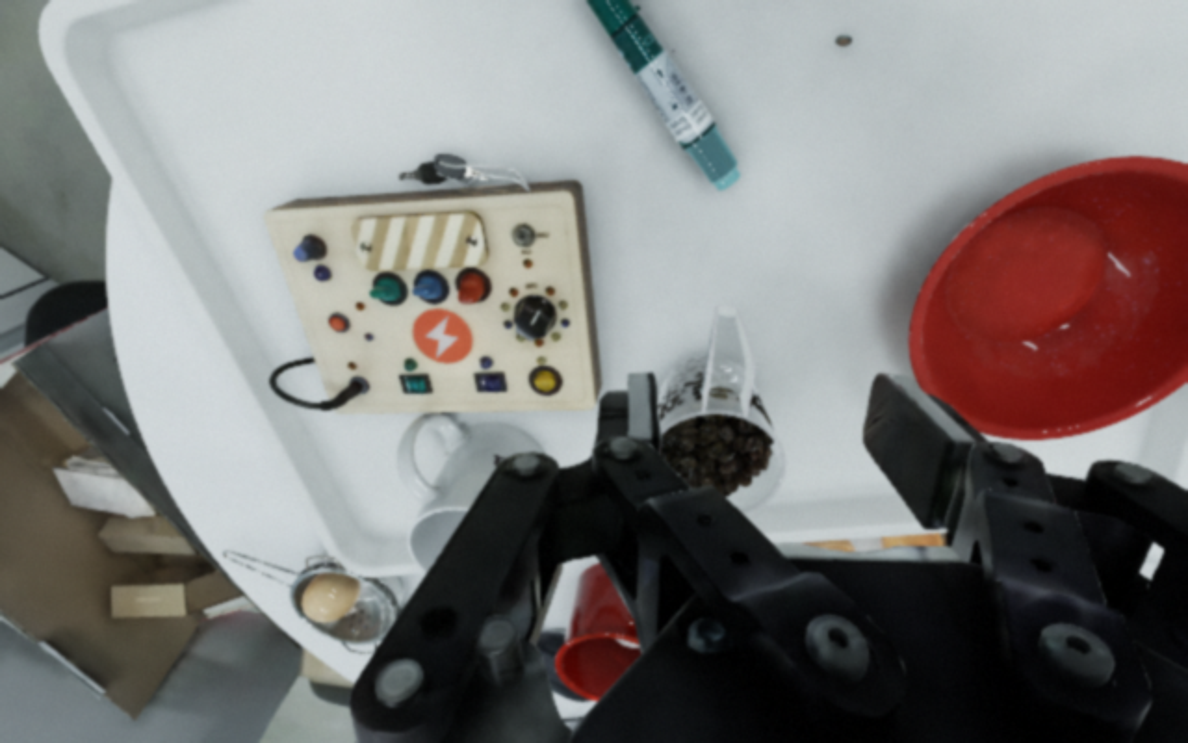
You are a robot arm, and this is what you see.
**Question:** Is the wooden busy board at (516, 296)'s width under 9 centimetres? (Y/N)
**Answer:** N

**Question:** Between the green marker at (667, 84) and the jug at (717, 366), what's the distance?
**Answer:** approx. 15.6 centimetres

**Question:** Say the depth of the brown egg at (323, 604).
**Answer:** approx. 54.0 centimetres

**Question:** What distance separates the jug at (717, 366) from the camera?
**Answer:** approx. 35.7 centimetres

